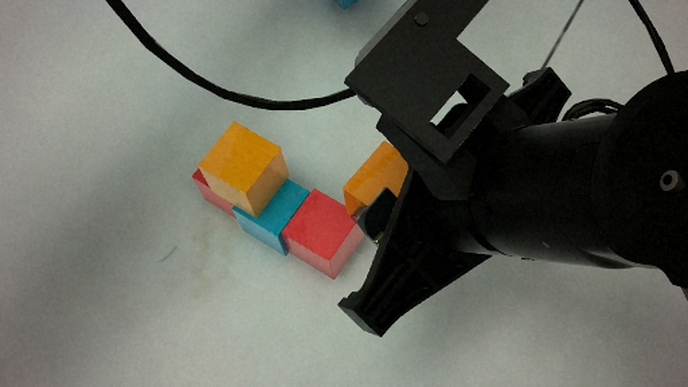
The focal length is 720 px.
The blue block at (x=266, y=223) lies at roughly nineteen inches from the camera.
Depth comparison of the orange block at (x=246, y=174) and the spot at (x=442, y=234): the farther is the orange block at (x=246, y=174).
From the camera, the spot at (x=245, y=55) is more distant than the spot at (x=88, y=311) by three inches.
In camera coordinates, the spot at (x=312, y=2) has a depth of twenty-four inches.
